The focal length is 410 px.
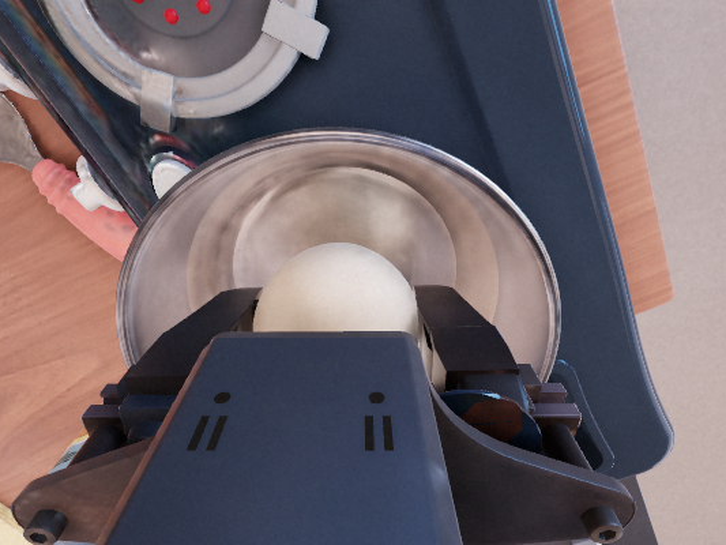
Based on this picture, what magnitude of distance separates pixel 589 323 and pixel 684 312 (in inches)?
45.89

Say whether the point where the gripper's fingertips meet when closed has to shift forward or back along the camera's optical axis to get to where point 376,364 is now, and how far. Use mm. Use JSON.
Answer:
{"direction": "back", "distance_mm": 79}

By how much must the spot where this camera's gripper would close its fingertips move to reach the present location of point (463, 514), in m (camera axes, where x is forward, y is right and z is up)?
(-0.059, 0.024, -0.028)

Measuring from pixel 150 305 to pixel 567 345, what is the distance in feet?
0.53

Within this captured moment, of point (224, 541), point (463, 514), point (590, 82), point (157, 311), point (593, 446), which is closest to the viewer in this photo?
point (224, 541)

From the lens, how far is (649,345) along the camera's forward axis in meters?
1.12

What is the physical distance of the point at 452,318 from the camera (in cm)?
10.0

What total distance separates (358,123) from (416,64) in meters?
0.03

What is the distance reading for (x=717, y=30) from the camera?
79.4 cm

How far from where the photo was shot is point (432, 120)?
5.50 inches

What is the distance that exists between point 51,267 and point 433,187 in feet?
0.64

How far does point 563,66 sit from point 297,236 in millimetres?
102

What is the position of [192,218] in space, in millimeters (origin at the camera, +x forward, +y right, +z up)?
(118, -49, 15)

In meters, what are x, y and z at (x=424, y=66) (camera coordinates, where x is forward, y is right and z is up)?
(0.132, 0.020, 0.066)

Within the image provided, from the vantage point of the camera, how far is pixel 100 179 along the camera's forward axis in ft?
0.50

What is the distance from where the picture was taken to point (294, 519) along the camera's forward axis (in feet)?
0.10

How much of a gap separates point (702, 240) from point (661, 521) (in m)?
1.08

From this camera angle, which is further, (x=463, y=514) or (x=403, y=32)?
(x=403, y=32)

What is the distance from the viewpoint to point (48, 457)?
0.870ft

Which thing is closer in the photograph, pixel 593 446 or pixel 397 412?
pixel 397 412

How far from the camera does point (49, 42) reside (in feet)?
0.42

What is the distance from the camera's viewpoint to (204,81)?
0.422 ft

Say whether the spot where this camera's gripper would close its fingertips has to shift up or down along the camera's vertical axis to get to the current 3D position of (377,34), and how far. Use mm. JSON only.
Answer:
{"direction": "up", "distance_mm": 86}

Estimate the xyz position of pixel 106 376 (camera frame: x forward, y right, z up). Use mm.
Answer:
(237, -148, -60)

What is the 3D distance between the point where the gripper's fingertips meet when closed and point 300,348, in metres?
0.08

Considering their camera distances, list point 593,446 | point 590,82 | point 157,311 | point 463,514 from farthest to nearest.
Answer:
point 593,446
point 590,82
point 157,311
point 463,514

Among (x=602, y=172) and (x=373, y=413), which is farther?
(x=602, y=172)
